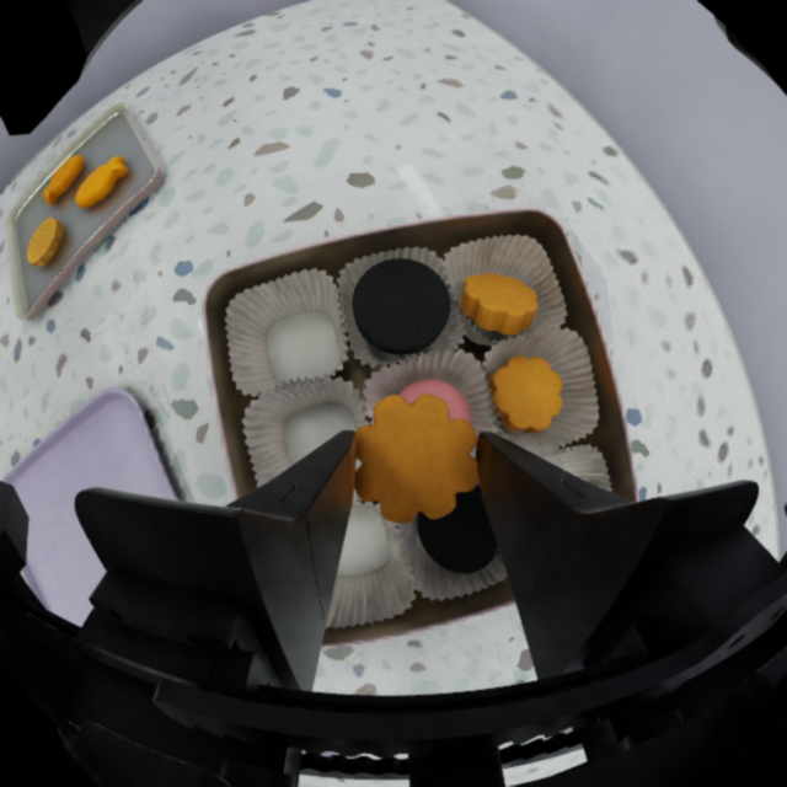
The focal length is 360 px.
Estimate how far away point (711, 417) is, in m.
0.20
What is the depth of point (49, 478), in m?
0.18
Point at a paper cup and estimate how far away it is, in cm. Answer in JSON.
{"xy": [287, 343], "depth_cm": 19.7}
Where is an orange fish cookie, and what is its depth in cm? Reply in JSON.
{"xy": [89, 188], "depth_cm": 19.3}
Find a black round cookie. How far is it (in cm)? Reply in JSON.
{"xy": [406, 304], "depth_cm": 16.2}
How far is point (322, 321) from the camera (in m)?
0.20
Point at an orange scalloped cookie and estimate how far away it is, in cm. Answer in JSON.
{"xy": [396, 464], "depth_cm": 10.8}
